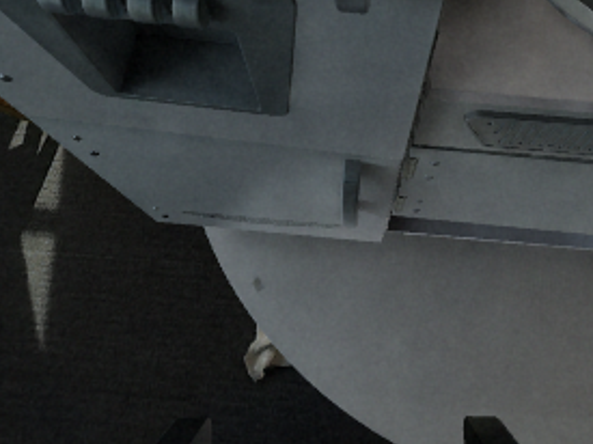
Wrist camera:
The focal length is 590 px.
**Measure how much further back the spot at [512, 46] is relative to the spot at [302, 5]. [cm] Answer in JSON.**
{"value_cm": 6.5}

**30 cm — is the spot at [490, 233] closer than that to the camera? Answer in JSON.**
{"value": false}

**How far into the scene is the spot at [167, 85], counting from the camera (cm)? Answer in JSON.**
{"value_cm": 33.7}

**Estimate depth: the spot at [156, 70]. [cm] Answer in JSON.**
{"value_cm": 34.0}

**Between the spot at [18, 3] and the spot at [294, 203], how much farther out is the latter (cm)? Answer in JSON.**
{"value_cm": 28.6}

